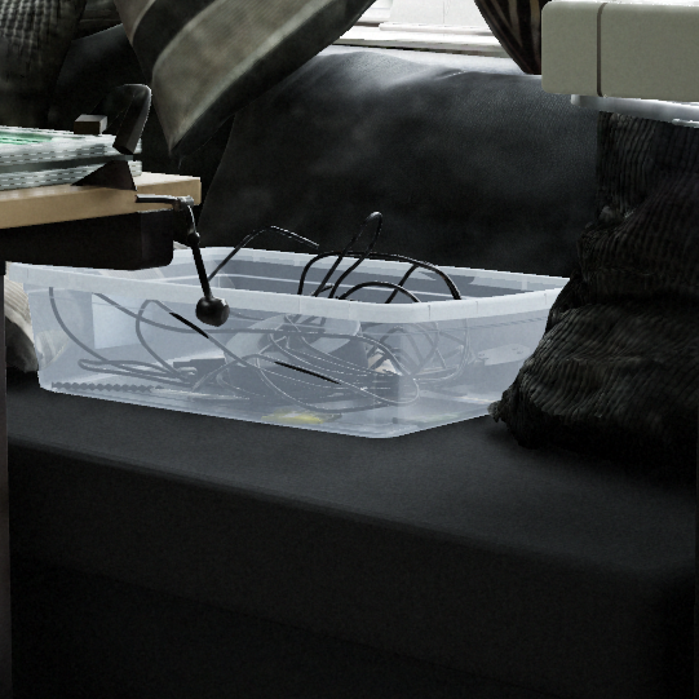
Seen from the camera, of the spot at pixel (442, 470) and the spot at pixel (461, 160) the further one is the spot at pixel (461, 160).
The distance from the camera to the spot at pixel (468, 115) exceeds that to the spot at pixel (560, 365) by 0.47 m.
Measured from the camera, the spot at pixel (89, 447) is 3.11 m away.
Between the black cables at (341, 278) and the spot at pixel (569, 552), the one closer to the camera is the spot at pixel (569, 552).
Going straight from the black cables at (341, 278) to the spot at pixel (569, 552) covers 0.81 m.
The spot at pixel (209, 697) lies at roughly 3.06 m from the camera.
